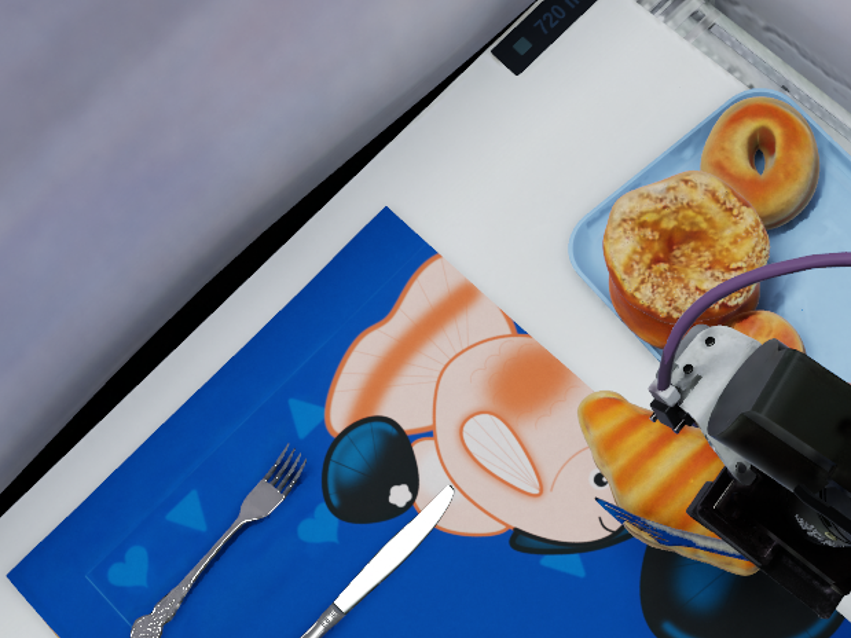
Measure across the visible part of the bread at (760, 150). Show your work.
True span ≈ 9.9 cm
Edges: (721, 115), (812, 197)
Span in the image = √((812 - 721)² + (197 - 115)²) = 122 px
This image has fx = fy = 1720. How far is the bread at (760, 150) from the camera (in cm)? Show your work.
Depth = focal length · true span / span in the image = 1720 · 9.9 / 122 = 139.6 cm
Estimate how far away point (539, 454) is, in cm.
131.4
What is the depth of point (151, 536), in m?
1.34
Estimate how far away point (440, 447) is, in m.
1.33
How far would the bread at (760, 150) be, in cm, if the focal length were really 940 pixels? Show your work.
Depth = focal length · true span / span in the image = 940 · 9.9 / 122 = 76.3 cm
